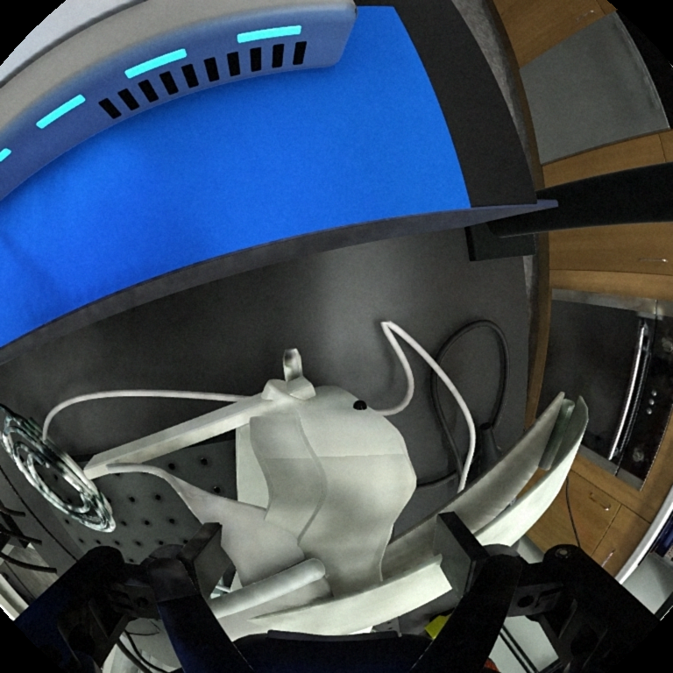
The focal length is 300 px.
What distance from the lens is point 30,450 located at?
0.124 metres

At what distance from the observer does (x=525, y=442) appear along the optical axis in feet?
0.399

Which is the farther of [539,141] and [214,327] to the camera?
[539,141]

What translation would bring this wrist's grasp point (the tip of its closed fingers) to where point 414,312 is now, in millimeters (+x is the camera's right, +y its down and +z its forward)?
(54, -101, 84)

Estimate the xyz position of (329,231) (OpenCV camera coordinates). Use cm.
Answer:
(-0.2, -3.4, 9.2)

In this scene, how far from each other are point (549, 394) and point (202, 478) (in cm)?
125.5

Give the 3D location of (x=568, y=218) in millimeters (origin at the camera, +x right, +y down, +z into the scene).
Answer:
(130, -66, 122)

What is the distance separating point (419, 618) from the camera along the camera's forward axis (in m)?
0.292

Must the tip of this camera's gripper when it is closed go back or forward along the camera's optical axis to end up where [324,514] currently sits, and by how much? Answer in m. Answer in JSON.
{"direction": "back", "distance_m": 0.022}

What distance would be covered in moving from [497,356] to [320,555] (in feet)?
0.656

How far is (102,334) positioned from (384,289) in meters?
0.193

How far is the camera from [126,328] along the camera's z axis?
6.32 inches

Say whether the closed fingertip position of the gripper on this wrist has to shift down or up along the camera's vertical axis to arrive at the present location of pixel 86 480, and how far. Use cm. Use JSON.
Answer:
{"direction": "down", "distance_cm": 2.3}

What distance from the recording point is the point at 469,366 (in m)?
0.216

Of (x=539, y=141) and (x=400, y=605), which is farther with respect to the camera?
(x=539, y=141)

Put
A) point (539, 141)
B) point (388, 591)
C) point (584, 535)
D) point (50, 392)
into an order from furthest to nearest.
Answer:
1. point (539, 141)
2. point (584, 535)
3. point (50, 392)
4. point (388, 591)

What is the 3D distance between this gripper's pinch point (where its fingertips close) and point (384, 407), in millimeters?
103

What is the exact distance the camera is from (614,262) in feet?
2.174

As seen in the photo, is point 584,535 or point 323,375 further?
point 584,535

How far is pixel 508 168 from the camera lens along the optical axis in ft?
0.326

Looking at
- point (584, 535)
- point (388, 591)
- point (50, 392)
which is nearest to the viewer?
point (388, 591)

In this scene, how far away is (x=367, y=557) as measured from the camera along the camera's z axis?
0.320ft

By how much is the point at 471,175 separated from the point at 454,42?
0.078m

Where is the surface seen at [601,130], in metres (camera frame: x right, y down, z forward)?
(0.920, -0.716, 0.551)

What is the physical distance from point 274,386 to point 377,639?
0.099m

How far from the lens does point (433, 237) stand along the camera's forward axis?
19.2 centimetres

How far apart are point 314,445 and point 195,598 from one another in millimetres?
63
